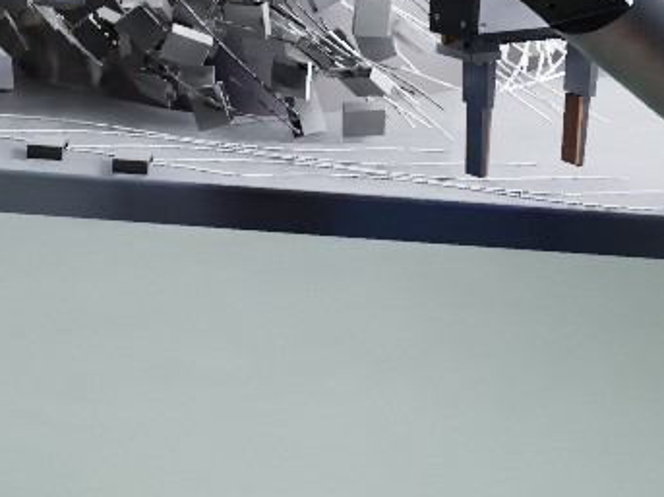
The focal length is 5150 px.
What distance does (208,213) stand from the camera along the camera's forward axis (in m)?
3.455

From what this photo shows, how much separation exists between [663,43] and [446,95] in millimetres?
695

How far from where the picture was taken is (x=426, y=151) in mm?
3560

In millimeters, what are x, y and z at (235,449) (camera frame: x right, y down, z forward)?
(-102, 213, 5454)

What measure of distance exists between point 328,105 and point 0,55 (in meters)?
0.235

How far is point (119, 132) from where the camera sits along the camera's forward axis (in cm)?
357.4

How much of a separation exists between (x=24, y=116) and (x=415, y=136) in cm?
27.4

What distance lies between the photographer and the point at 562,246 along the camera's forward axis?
3448mm

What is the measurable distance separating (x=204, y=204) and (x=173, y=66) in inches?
6.75

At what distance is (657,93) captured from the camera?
121.81 inches

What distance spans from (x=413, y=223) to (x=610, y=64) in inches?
15.97

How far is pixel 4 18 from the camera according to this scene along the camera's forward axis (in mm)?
3677

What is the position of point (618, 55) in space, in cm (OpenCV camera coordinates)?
(17.0, -11.5, 305.5)

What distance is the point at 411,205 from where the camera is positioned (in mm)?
3445

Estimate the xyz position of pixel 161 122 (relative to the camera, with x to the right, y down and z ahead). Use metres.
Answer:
(-0.119, -0.088, 3.608)

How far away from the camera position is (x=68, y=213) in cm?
346.0

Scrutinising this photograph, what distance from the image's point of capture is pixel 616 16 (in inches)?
119.15
